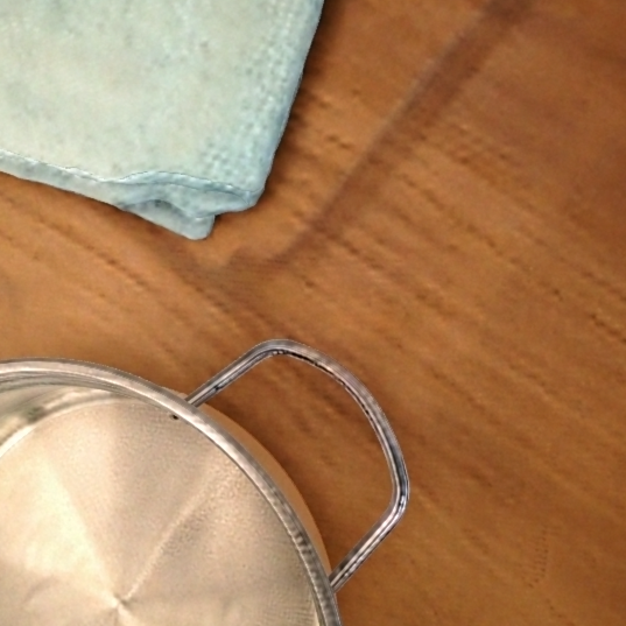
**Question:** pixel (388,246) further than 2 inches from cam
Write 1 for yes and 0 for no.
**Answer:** 1

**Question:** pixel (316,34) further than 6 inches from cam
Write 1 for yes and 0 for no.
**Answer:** 0

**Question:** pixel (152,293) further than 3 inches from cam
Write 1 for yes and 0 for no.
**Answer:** 1

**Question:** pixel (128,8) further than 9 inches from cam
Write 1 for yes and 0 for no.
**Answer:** 0

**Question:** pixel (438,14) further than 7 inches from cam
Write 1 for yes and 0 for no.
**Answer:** 0

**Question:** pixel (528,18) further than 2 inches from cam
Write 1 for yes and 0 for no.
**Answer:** 1

